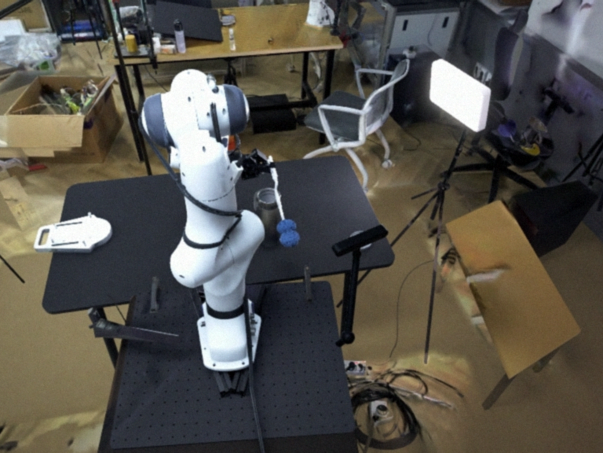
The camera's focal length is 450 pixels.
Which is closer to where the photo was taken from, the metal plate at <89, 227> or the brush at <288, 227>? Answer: The brush
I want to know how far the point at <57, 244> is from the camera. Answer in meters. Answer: ~1.66m
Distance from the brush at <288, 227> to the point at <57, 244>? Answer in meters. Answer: ~0.93m
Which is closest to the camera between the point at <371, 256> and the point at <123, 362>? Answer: The point at <123, 362>
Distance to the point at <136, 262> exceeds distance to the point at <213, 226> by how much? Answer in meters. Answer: ~0.69m
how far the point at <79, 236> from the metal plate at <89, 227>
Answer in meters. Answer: ~0.05m
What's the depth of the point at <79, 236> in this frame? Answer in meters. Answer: ~1.69m
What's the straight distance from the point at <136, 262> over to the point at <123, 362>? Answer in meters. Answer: ~0.46m
